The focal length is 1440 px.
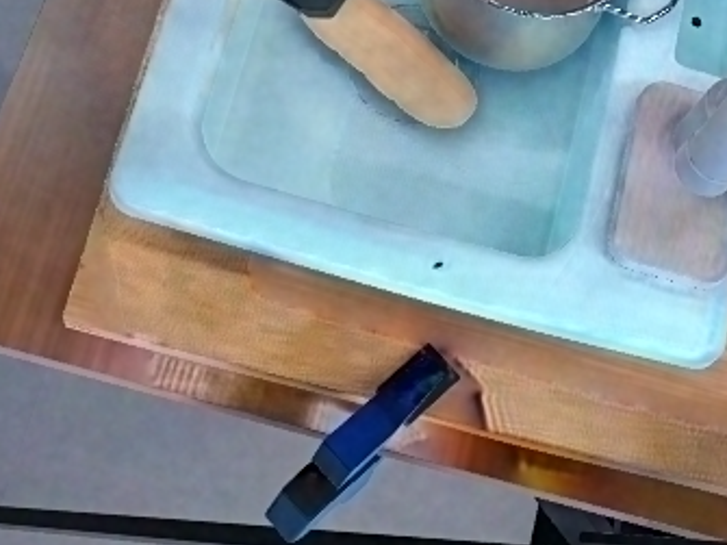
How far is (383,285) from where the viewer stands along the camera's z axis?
589 millimetres

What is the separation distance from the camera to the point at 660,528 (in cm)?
67.1

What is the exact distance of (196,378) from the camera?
2.156 ft

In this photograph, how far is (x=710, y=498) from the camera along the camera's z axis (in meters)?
0.668

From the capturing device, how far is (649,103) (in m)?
0.609

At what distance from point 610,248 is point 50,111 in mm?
275

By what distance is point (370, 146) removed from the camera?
0.660 meters

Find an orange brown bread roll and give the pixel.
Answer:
[389,61]

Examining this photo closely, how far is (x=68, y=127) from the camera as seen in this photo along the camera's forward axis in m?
0.685

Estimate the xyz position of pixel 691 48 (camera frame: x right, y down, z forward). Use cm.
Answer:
(15.6, -10.6, 67.1)

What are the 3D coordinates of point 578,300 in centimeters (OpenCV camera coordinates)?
(8.8, 1.2, 58.8)

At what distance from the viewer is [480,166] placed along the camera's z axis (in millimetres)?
663

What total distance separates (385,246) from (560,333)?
81mm
